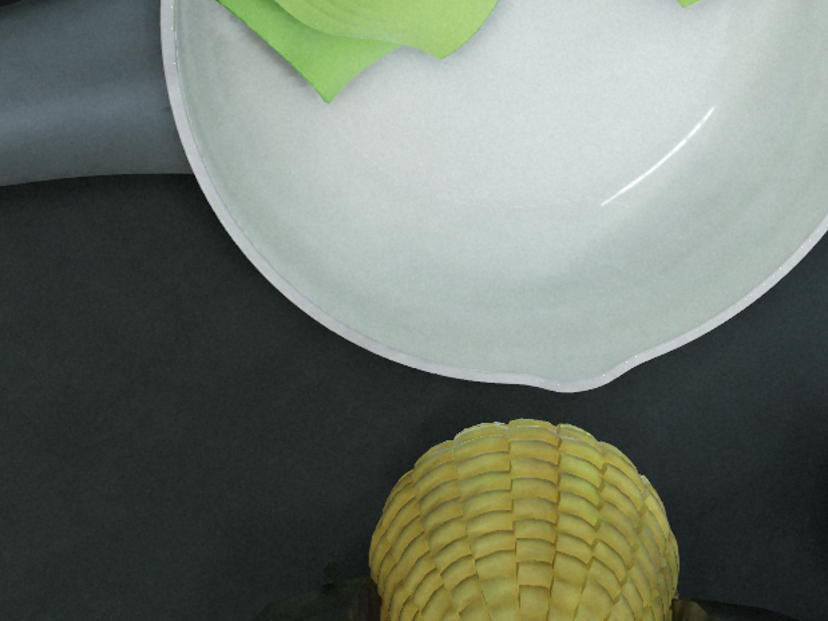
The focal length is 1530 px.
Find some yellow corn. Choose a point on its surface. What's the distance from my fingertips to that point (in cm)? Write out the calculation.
Where the fingertips would meet: at (521, 602), depth: about 19.6 cm
Yellow corn: at (582, 578), depth: about 16.7 cm
Ahead = object depth - fingertip depth = 16.7 - 19.6 = -2.9 cm
Right of the fingertips: about 0.6 cm
Down from the fingertips: about -0.9 cm
Straight-line distance = sqrt(ahead^2 + right^2 + down^2) = sqrt((-2.9)^2 + 0.6^2 + (-0.9)^2) = 3.1 cm
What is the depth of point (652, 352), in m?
0.251
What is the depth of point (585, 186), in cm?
27.1
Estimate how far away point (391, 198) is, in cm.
26.3
